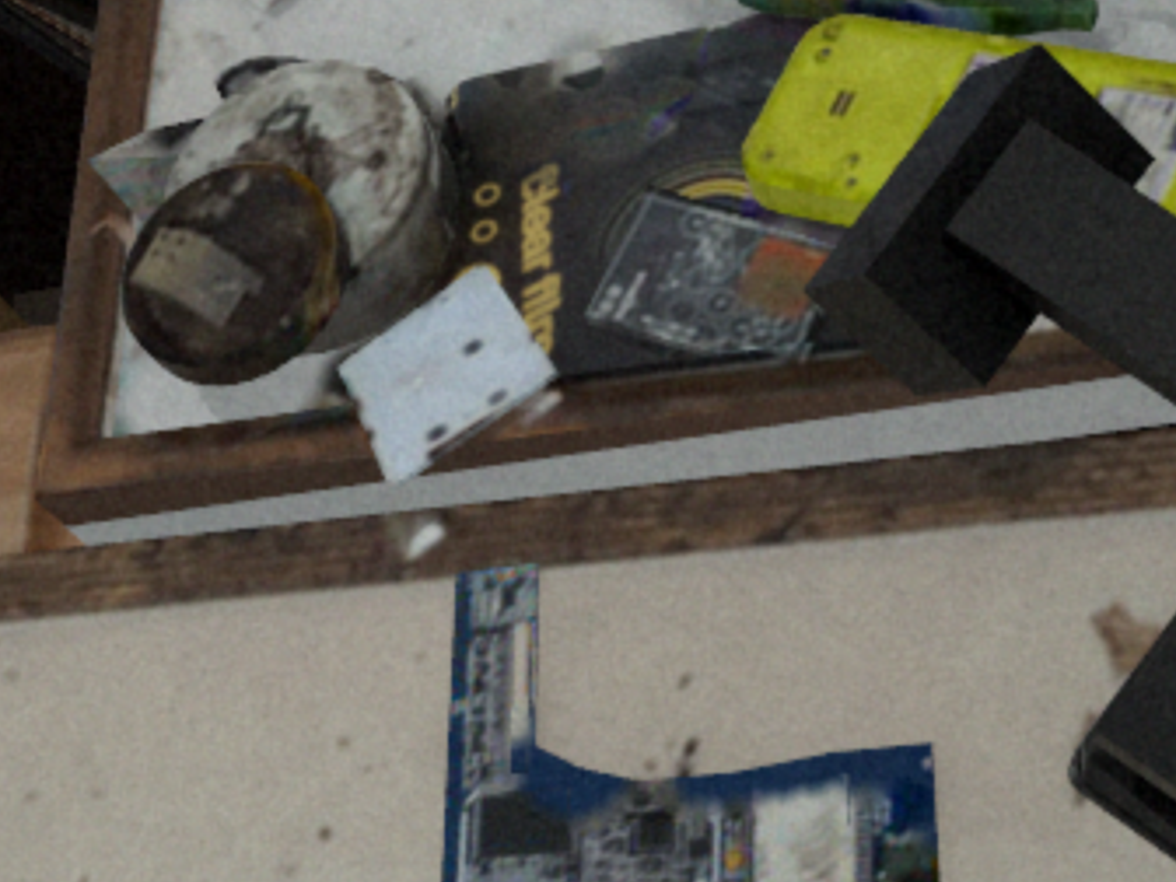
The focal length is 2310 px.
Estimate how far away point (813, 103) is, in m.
0.496
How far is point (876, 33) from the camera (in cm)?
50.0
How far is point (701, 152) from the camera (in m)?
0.518
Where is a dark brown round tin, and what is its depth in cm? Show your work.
Pixel: (190, 288)
Endpoints: (152, 356), (318, 190)
Span in the image = √((318 − 152)² + (356 − 190)²) = 235 px
Physical span ≈ 5.2 cm
Depth = focal length × physical span / span in the image = 2310 × 5.2 / 235 = 51.1 cm
